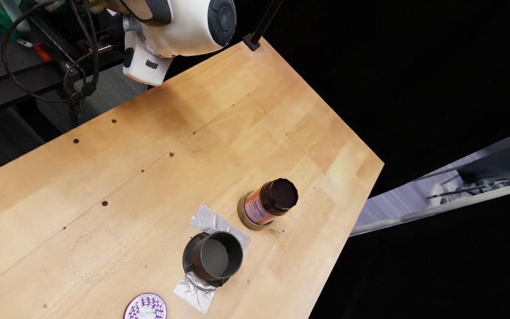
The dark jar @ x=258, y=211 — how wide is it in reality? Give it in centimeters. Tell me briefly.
The dark jar @ x=258, y=211 measures 6.8 centimeters across.
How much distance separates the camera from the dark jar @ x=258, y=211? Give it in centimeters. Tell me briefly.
Relative to the camera, the dark jar @ x=258, y=211 sits at a depth of 55.2 centimeters.
